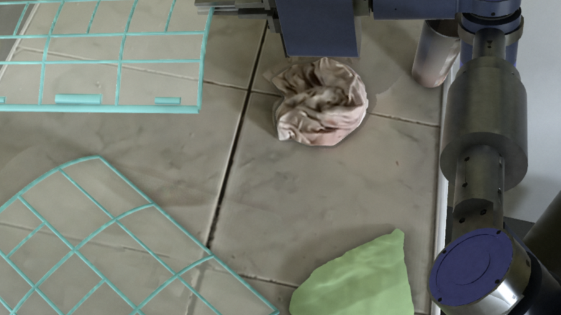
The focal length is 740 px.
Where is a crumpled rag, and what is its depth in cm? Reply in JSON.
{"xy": [330, 86], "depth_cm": 95.6}
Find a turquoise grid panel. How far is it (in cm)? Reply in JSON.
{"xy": [109, 15], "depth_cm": 87.2}
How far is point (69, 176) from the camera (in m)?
0.866
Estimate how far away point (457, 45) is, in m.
0.927
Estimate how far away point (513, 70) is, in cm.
68.8
